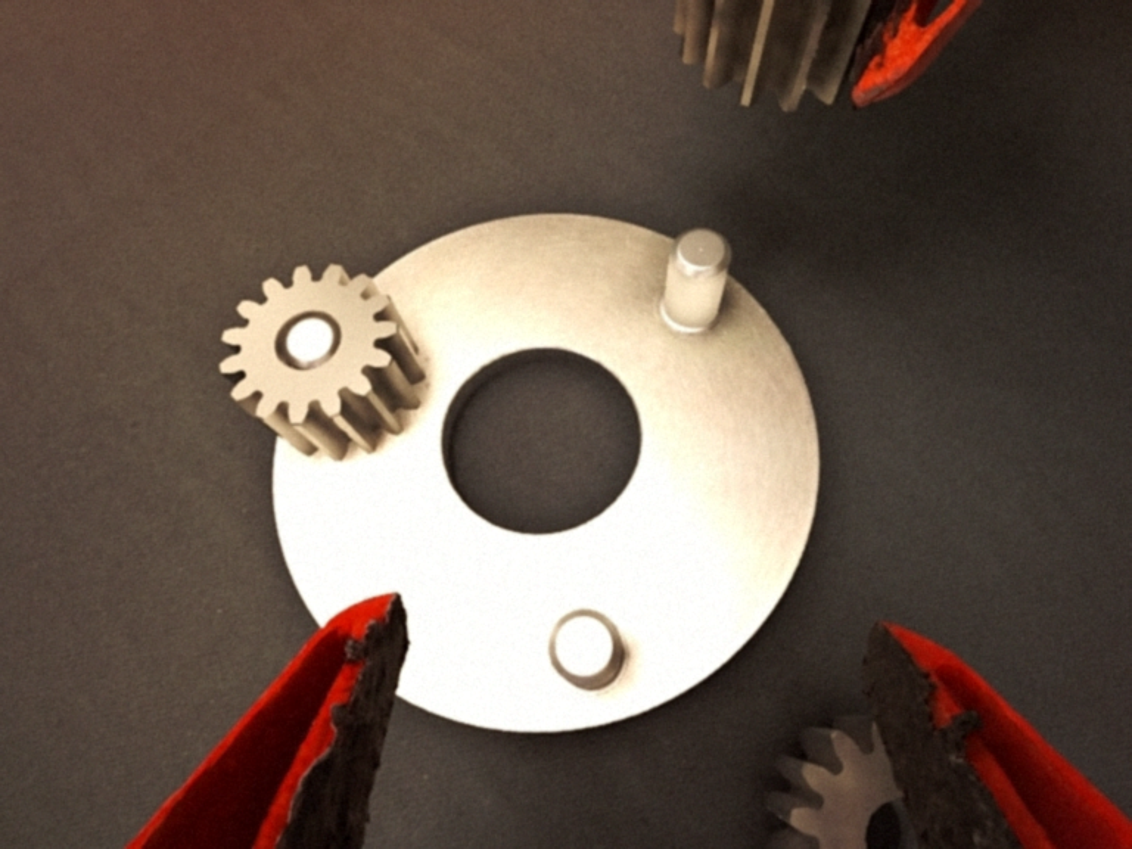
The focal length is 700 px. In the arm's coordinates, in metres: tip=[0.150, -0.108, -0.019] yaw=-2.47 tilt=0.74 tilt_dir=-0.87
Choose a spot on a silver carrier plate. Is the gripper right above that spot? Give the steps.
Silver carrier plate: at (703, 451)
Where the gripper would land: (631, 669)
Error right in the picture ≈ 0.015 m
Error up in the picture ≈ 0.052 m
Picture right, in the arm's axes = (cos(yaw), sin(yaw)) = (cos(-2.47), sin(-2.47)) = (-0.783, -0.622)
Picture up, in the arm's axes = (-sin(yaw), cos(yaw)) = (0.622, -0.783)
Move = error right * picture right + error up * picture up = 0.015 * (-0.783, -0.622) + 0.052 * (0.622, -0.783) = (0.021, -0.050) m
Goal = tip + move = (0.150, -0.108) + (0.021, -0.050) = (0.171, -0.158) m
Distance to move = sqrt(0.021^2 + (-0.050)^2) = 0.054 m
Lined up (within 0.02 m)? 0.054 >= 0.02, so no
